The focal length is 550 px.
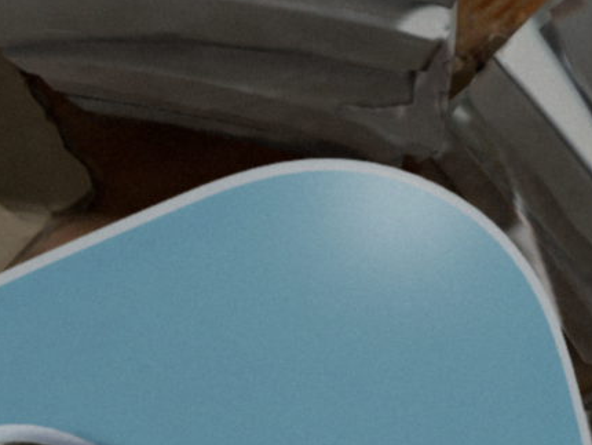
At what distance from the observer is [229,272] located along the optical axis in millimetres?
120

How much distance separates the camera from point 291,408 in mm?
118

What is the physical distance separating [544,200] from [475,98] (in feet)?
0.243

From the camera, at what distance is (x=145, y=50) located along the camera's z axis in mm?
228

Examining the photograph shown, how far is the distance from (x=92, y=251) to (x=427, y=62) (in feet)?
0.461

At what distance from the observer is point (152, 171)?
1.211 feet

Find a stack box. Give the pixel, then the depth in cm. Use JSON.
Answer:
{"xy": [580, 174], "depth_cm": 20.5}

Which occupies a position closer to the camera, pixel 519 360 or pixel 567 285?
pixel 519 360

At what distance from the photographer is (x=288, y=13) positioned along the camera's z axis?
178 mm

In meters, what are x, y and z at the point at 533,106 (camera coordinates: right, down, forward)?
(0.092, -0.046, 0.199)

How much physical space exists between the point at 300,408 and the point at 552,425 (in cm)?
6.4

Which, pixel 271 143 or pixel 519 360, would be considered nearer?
pixel 519 360

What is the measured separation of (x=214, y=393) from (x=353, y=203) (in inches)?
2.07

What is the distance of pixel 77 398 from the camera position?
0.114 meters

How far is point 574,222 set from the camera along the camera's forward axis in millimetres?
234

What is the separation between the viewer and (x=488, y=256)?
12.5cm

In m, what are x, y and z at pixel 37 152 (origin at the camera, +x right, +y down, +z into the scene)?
(-0.179, -0.052, 0.356)
